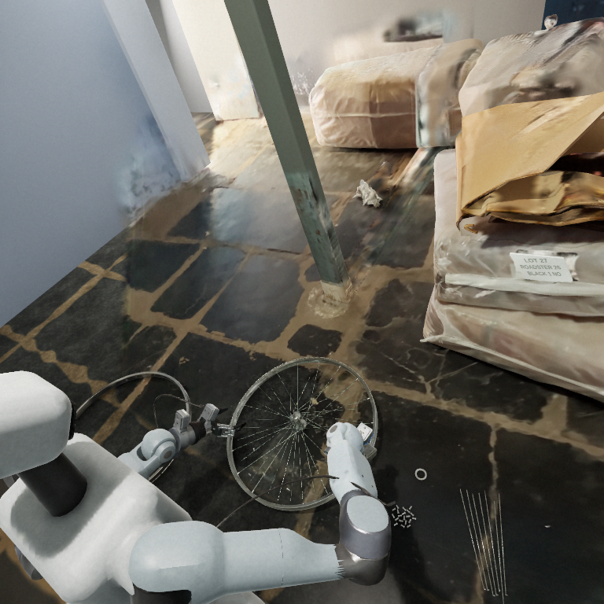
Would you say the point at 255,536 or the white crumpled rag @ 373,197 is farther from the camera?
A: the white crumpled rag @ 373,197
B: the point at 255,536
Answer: A: the white crumpled rag @ 373,197
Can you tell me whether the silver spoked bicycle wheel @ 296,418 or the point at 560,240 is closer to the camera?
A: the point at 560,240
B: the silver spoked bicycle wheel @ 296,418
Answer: A: the point at 560,240
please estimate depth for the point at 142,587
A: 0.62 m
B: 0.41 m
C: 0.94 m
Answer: A: 0.62 m
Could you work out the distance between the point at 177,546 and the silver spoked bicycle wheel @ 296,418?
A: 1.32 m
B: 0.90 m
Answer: B: 0.90 m
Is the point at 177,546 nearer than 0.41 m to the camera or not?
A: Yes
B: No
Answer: B: No
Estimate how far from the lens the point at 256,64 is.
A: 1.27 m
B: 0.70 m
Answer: A: 1.27 m
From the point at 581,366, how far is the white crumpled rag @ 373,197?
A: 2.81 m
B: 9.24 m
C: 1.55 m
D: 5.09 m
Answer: C: 1.55 m
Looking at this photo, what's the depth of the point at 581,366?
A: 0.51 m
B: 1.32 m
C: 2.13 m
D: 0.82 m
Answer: B: 1.32 m
